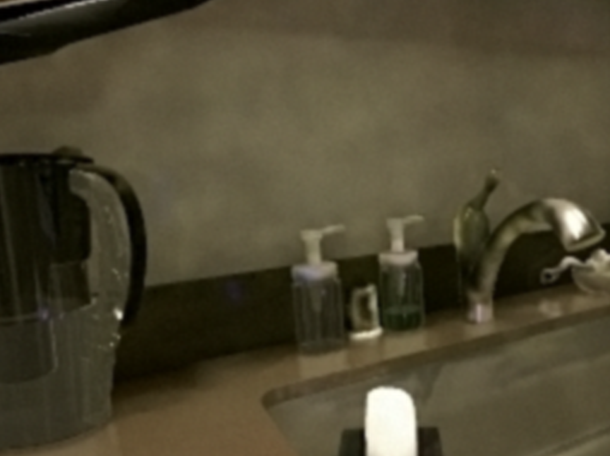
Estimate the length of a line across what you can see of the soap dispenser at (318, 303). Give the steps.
Real size ≈ 16.2 cm
Edge pixels: (318, 228), (318, 352)
Size in the image = 352 − 228 = 124 px
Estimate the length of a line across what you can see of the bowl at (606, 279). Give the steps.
Real size ≈ 7.7 cm
Edge pixels: (597, 249), (604, 294)
Size in the image = √((604 − 597)² + (294 − 249)²) = 46 px
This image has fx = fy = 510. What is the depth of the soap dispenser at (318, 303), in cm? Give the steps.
Distance from the camera = focal length × real size / size in the image = 510 × 16.2 / 124 = 66.6 cm
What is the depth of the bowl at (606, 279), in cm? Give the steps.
Distance from the camera = focal length × real size / size in the image = 510 × 7.7 / 46 = 85.4 cm
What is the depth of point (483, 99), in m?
0.865
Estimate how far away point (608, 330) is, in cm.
81.4
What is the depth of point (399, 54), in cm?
78.6
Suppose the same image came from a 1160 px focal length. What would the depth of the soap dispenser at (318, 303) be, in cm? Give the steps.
Distance from the camera = focal length × real size / size in the image = 1160 × 16.2 / 124 = 151.5 cm
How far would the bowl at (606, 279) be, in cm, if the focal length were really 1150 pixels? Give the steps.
Distance from the camera = focal length × real size / size in the image = 1150 × 7.7 / 46 = 192.5 cm
